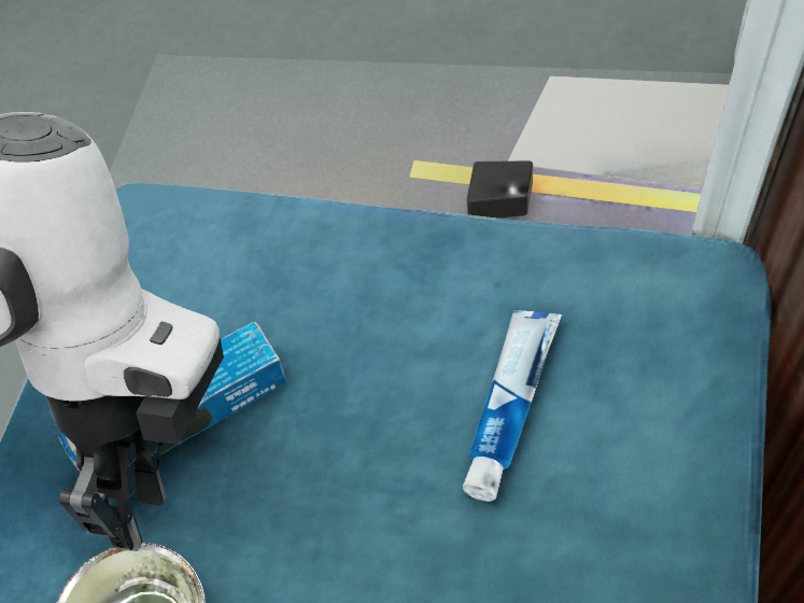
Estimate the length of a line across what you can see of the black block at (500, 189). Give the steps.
Actual span ≈ 11.6 cm
Opposite edges: (468, 189), (531, 189)
Apparent span = 531 − 468 = 63 px
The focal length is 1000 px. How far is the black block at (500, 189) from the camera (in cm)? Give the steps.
Depth = focal length × actual span / apparent span = 1000 × 11.6 / 63 = 184.1 cm
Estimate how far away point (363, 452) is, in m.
0.89
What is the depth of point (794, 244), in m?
0.83
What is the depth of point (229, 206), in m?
1.06
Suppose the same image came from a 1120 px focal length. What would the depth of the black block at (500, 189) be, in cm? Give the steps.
Depth = focal length × actual span / apparent span = 1120 × 11.6 / 63 = 206.2 cm
